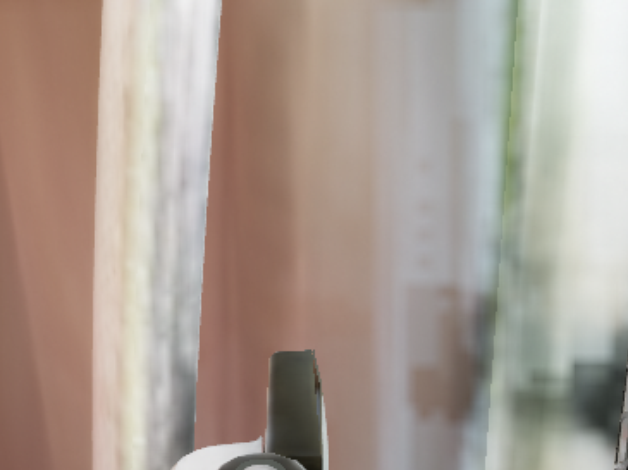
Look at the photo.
### Up or down relative to the camera picture to get the arm pointing at the spot at pixel (389, 176)?
Up in the wrist-cam view.

### Should the TCP slide left or right to align with the spot at pixel (267, 81)?
Looks like left.

### Could you estimate how far the spot at pixel (35, 98) is from the fingertips of the gripper, in inches?
approx 9.7in

### Going 0.87in along the direction the fingers point: short of the spot at pixel (267, 81) still?
yes

